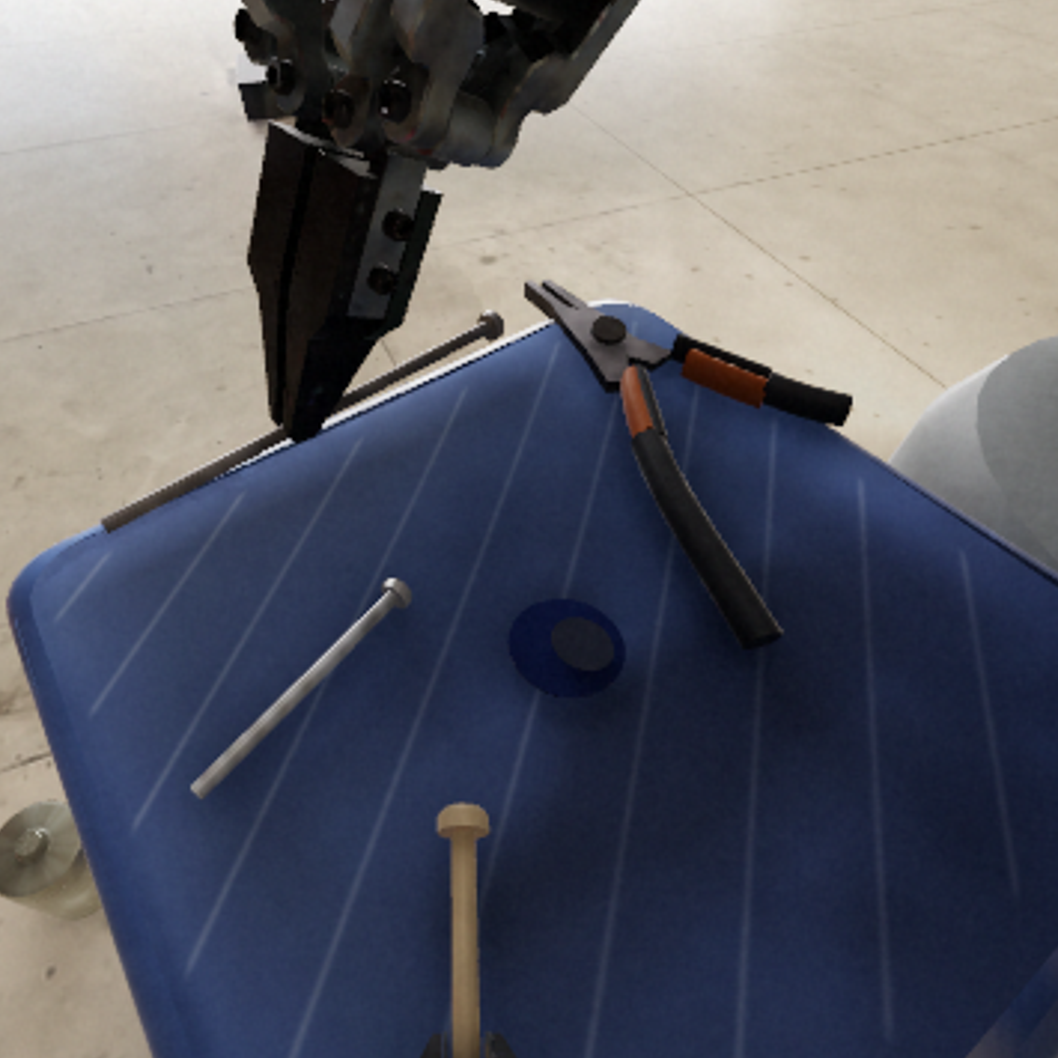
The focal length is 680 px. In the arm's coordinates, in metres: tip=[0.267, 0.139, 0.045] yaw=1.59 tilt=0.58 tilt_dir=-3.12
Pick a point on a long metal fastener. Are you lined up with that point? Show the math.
Long metal fastener: at (278, 433)
Going straight down, the gripper lands at: (461, 1049)
Offset right in the picture ≈ -0.041 m
Offset up in the picture ≈ 0.113 m
Picture right, in the arm's axes = (cos(yaw), sin(yaw)) = (cos(1.59), sin(1.59)) = (-0.019, 1.000)
Picture up, in the arm's axes = (-sin(yaw), cos(yaw)) = (-1.000, -0.019)
Move = offset right · picture right + offset up · picture up = -0.041 · (-0.019, 1.000) + 0.113 · (-1.000, -0.019) = (-0.112, -0.043) m
New position = tip + move = (0.267, 0.139) + (-0.112, -0.043) = (0.155, 0.096) m
Distance to move = √((-0.112)² + (-0.043)²) = 0.120 m
Lined up (within 0.02 m)? 0.120 ≥ 0.02, so no
